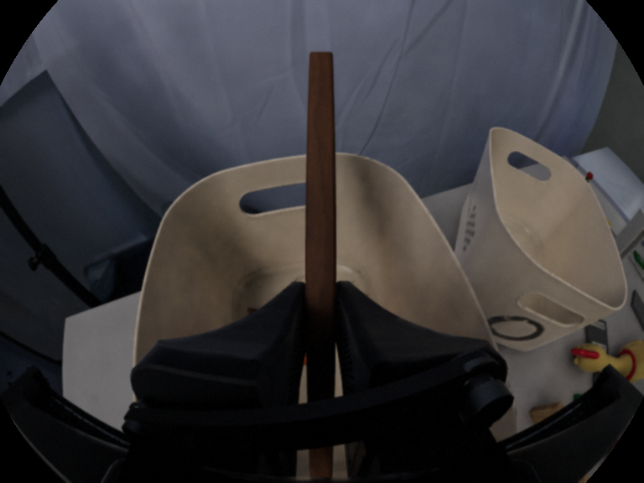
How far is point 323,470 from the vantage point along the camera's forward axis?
73 millimetres

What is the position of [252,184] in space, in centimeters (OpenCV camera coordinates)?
(-5.7, -4.7, 19.4)

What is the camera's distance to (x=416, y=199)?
155 millimetres

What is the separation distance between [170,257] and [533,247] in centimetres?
47.5

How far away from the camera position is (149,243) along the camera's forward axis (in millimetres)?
498

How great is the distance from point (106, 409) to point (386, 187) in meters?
0.402

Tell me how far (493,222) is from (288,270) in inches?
8.55

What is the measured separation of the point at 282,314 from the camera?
0.061 metres

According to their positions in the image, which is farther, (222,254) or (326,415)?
(222,254)

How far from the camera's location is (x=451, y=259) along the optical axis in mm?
128

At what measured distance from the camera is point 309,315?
77 mm

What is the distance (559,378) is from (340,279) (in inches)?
13.14

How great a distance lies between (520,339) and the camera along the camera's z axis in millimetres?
184

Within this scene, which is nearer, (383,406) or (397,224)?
(383,406)

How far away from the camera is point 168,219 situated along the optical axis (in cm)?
15.2

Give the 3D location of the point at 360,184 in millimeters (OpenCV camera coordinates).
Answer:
(32, -48, 201)
